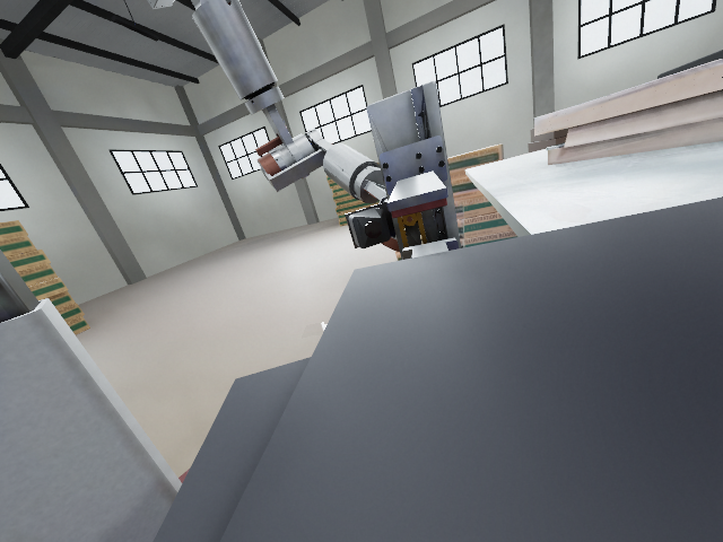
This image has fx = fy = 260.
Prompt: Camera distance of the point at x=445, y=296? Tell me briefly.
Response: Maybe 2.9 in.

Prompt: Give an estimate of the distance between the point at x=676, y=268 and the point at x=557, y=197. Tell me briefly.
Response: Close to 13.5 in.

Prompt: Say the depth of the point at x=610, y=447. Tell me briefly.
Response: 1.2 in.

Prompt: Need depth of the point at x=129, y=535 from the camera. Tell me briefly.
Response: Estimated at 14.1 in.

